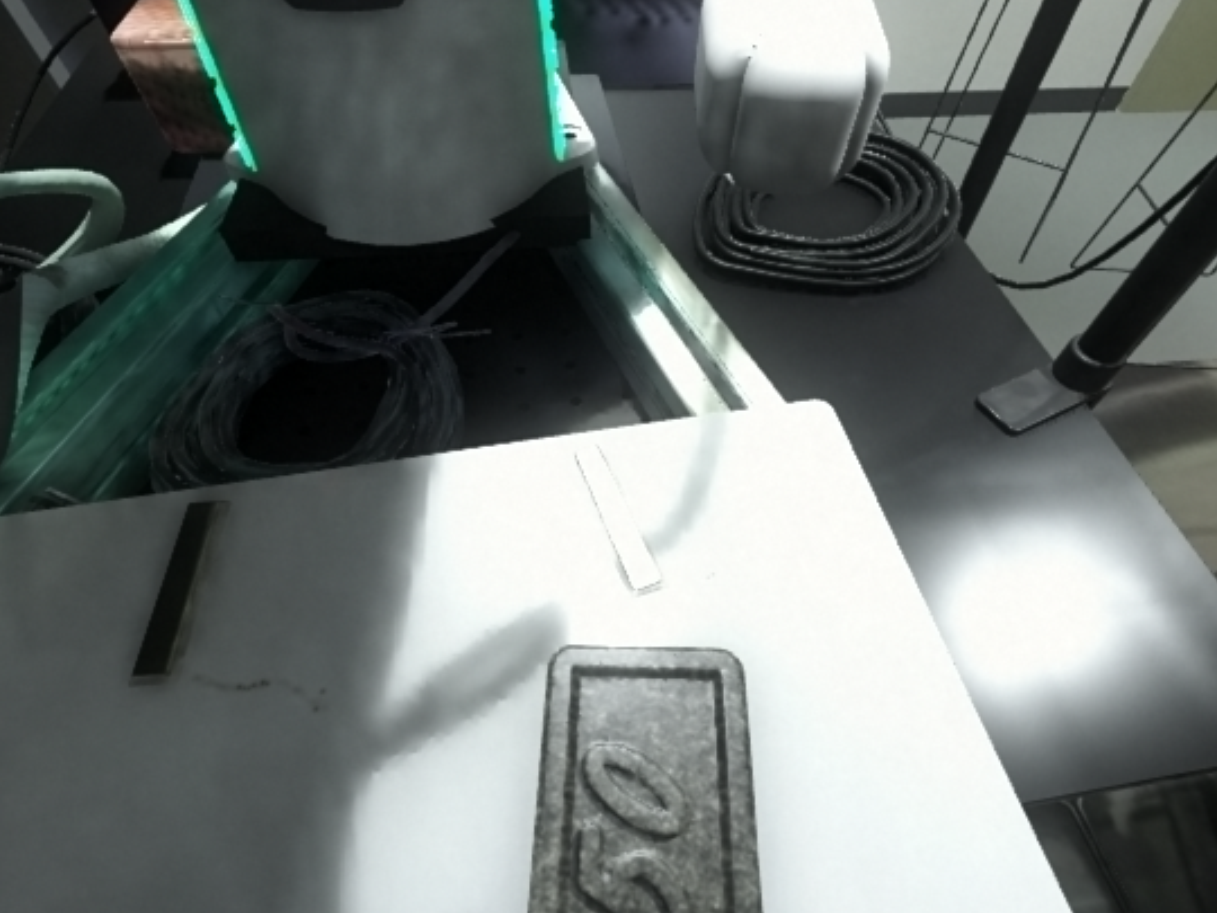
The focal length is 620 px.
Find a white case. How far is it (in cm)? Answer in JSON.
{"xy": [801, 111], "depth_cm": 34.6}
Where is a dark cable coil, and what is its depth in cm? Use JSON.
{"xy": [228, 388], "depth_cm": 28.5}
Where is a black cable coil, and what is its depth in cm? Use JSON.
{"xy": [936, 194], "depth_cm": 41.6}
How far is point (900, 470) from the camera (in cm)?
30.3
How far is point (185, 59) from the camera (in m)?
0.373
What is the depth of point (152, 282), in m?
0.286
